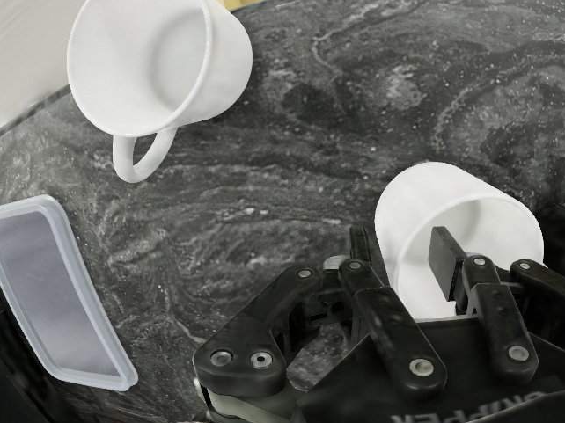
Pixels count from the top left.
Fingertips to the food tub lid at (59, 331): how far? 37.1 cm
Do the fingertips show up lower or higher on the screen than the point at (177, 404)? higher
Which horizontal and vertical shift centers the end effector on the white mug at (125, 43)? 15.4 cm left / 10.9 cm up
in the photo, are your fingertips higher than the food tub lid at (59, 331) yes
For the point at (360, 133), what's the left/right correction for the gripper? 1.5 cm left
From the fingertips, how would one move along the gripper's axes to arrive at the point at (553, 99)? 13.1 cm right / 7.8 cm up / 6.6 cm forward
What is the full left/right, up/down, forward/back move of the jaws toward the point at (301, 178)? 5.3 cm left / 1.6 cm up / 6.4 cm forward
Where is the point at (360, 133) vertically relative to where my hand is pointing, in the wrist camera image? 4.7 cm up
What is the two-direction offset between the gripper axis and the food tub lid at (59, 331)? 33.0 cm left / 15.8 cm down
